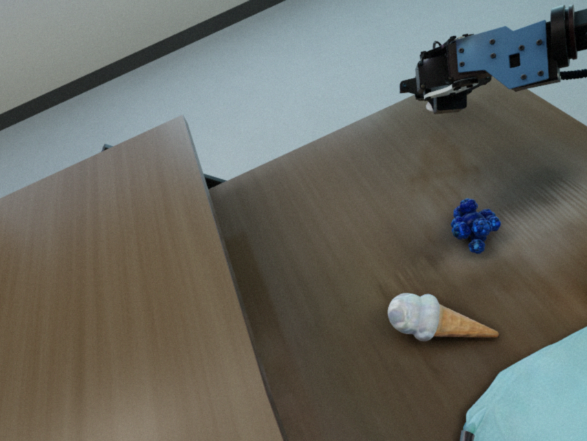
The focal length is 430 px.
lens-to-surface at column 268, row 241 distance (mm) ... 541
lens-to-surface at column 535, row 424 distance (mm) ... 348
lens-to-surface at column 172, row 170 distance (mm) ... 471
